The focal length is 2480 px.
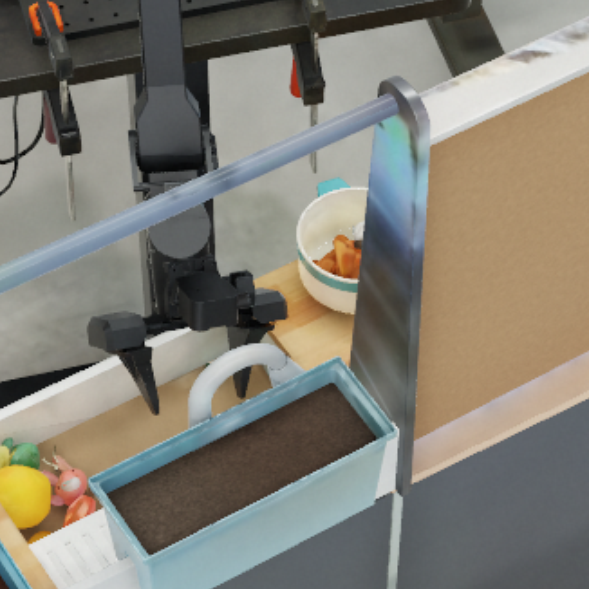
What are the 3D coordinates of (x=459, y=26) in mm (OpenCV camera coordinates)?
(233, -377, 3492)

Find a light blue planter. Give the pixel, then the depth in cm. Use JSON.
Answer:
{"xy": [277, 465], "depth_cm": 219.3}

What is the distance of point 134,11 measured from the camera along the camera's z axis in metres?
2.540

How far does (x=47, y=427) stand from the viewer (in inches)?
97.09

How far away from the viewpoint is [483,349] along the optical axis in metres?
2.333

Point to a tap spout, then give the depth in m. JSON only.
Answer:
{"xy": [257, 355], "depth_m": 2.184}

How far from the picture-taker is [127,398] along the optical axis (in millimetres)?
2507

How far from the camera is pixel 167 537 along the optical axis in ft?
7.039

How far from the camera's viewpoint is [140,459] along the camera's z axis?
217.7cm

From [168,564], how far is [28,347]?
1070 millimetres

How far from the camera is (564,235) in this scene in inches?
89.27

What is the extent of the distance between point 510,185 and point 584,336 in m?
0.320

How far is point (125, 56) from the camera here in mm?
2516

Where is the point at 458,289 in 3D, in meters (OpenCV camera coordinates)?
(0.147, -0.004, 2.229)
